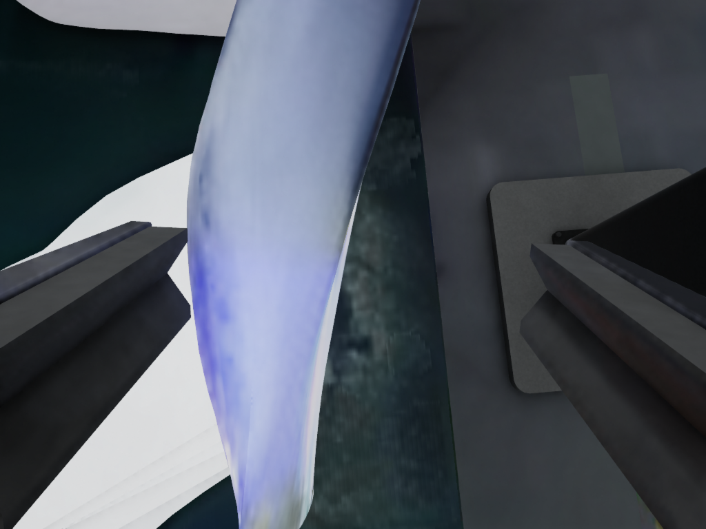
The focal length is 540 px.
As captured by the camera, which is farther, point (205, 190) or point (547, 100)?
point (547, 100)

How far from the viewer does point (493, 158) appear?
3.711ft

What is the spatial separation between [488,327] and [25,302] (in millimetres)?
1063

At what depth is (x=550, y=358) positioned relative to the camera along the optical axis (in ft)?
0.309

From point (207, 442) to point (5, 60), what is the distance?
0.883 ft

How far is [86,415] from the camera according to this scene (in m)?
0.070

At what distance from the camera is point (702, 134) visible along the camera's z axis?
44.97 inches

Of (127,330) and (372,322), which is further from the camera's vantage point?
(372,322)

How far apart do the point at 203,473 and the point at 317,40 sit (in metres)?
0.245

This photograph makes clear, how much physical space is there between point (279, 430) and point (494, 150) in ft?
3.621

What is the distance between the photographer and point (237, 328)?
11.0 centimetres

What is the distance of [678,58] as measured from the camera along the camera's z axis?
1171 mm

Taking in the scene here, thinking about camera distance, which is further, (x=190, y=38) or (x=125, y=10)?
(x=190, y=38)

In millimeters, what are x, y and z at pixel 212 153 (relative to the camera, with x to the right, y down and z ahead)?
(-30, -23, 112)

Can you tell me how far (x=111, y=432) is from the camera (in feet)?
0.936

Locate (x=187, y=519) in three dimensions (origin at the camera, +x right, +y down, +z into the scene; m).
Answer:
(-0.090, 0.140, 0.293)

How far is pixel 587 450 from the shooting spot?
1035mm
